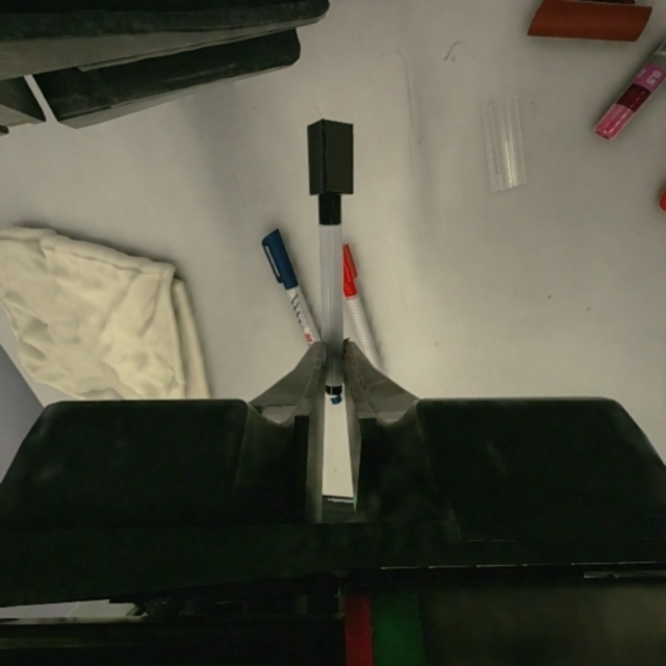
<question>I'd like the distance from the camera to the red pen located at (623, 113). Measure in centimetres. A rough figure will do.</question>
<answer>Approximately 15 centimetres.</answer>
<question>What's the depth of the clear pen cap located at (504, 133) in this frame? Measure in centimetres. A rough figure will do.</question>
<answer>Approximately 16 centimetres.</answer>
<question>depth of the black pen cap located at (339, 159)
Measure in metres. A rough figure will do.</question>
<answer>Approximately 0.12 metres.</answer>
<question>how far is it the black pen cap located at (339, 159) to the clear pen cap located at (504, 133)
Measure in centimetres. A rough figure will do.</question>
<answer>Approximately 10 centimetres.</answer>
